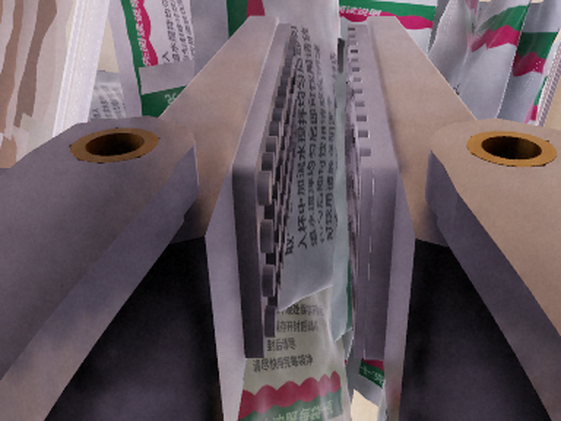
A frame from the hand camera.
1. Say how much deeper the spot at pixel (338, 141) sits than the spot at pixel (376, 132). Reply in plain English.
Taking the spot at pixel (376, 132) as the reference, the spot at pixel (338, 141) is farther away by 54 mm.
2. Say how much deeper the spot at pixel (317, 407) sits than the white sachet seen at (531, 120). Reply in plain English.
Taking the white sachet seen at (531, 120) as the reference, the spot at pixel (317, 407) is farther away by 56 mm.
3. Say how much deeper the spot at pixel (149, 59) sits than the spot at pixel (124, 136). Reply in plain English.
Taking the spot at pixel (124, 136) as the reference, the spot at pixel (149, 59) is farther away by 118 mm.
4. Say how much deeper the spot at pixel (382, 73) sits than the spot at pixel (221, 338). Reply in plain English.
Taking the spot at pixel (221, 338) as the reference, the spot at pixel (382, 73) is farther away by 24 mm.
5. I'd like to know the distance between the spot at pixel (338, 141) and the white sachet seen at (531, 120). Reply in plain English.
Measured point to point, the spot at pixel (338, 141) and the white sachet seen at (531, 120) are 33 mm apart.
6. Any idea how far the spot at pixel (124, 136) is from the spot at pixel (382, 73)? Reply in plain English.
The distance from the spot at pixel (124, 136) to the spot at pixel (382, 73) is 37 mm.
